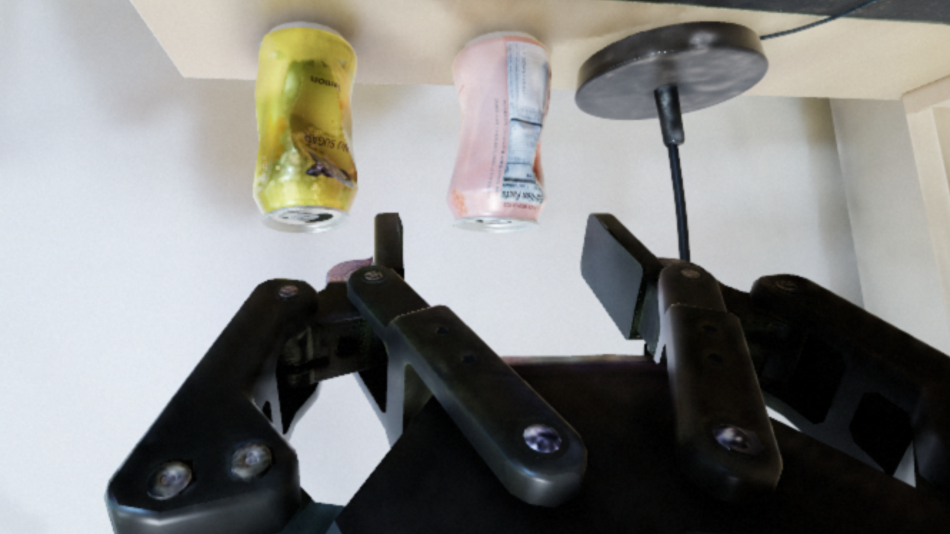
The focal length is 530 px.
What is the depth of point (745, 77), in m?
0.357
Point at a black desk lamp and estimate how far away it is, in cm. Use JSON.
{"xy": [679, 73], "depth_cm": 35.0}
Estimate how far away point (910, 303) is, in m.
0.703
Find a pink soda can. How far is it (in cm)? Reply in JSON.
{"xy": [512, 64], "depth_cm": 32.1}
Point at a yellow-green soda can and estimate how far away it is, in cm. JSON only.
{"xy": [310, 202], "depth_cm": 30.4}
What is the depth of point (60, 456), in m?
0.639
